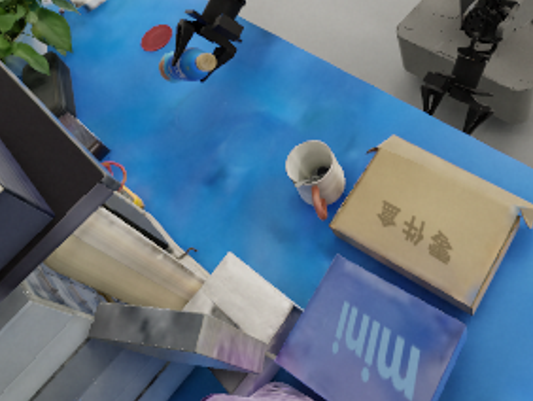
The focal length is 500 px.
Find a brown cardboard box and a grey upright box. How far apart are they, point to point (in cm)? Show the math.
Brown cardboard box: at (469, 218), depth ≈ 71.7 cm
Grey upright box: at (140, 335), depth ≈ 54.6 cm
Difference in the image plane ≈ 43.2 cm
Depth difference = 71.7 − 54.6 = 17.1 cm
Straight-line distance = √(difference in the image plane² + depth difference²) = √(43.2² + 17.1²) = 46.5 cm
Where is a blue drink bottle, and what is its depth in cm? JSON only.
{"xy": [186, 65], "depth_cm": 86.7}
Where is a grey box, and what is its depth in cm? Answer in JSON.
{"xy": [135, 383], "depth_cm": 69.8}
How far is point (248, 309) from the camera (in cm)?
72.2
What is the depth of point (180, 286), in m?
0.735
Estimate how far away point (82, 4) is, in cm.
137.5
